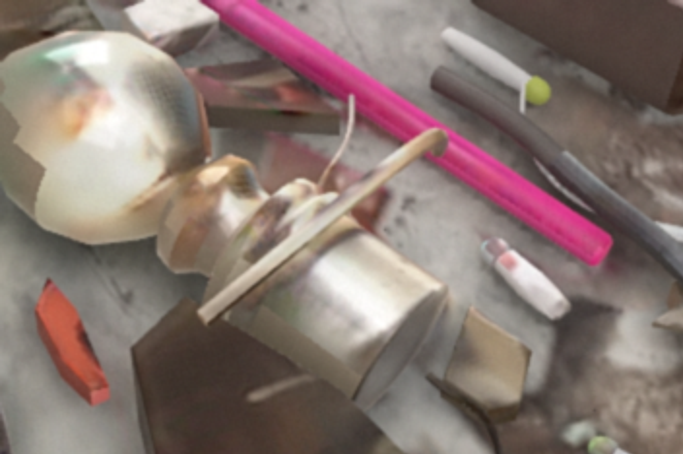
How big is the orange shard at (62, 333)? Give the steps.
Actual size ≈ 2.6 cm
Edges: (42, 293), (97, 403)
Size in pixels = sqrt((97 - 42)^2 + (403 - 293)^2) = 123 px
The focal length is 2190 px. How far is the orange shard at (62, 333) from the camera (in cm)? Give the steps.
Distance = focal length * actual size / size in pixels = 2190 * 2.6 / 123 = 46.3 cm
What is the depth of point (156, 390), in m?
0.42
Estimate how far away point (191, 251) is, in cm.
44.5
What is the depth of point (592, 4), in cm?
48.1
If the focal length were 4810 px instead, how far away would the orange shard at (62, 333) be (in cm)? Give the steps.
Distance = focal length * actual size / size in pixels = 4810 * 2.6 / 123 = 101.7 cm
